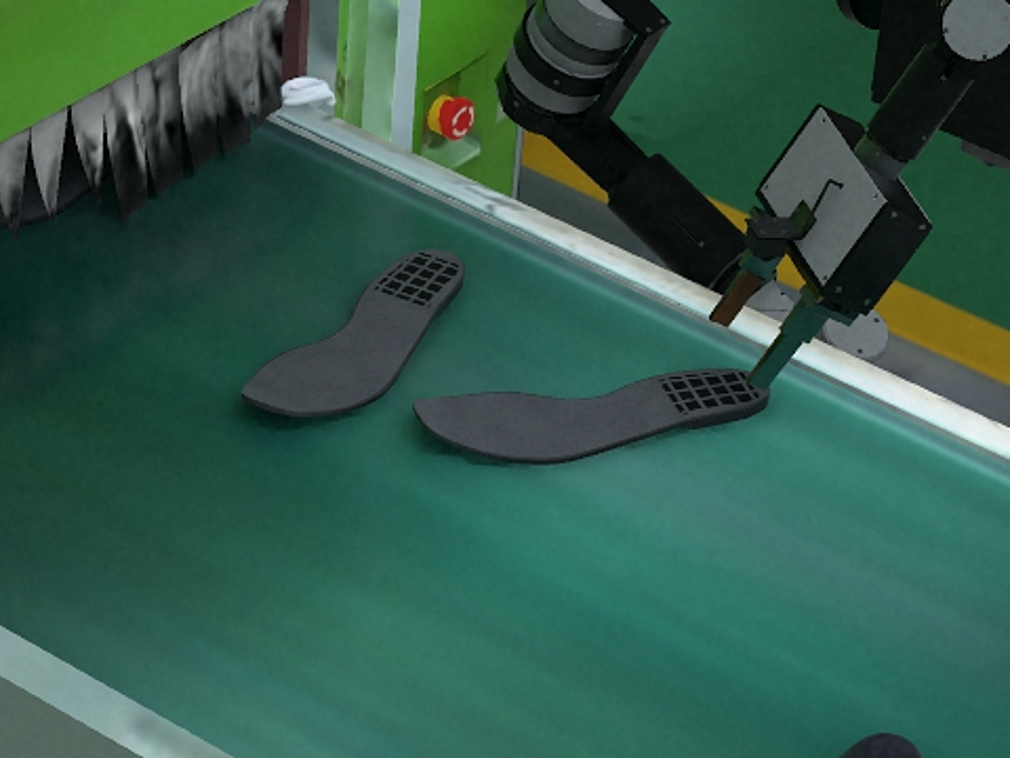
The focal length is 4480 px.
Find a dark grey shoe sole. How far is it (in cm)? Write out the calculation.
Location: (499, 426)
Opposite edges: (435, 437), (767, 401)
Size in pixels = √((767 - 435)² + (437 - 401)²) = 334 px
True size ≈ 25.6 cm
Depth = focal length × true size / size in pixels = 4480 × 25.6 / 334 = 343.4 cm
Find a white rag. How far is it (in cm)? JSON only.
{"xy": [304, 91], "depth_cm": 362.1}
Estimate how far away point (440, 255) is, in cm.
343.1
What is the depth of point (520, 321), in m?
3.38
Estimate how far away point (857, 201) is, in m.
3.17
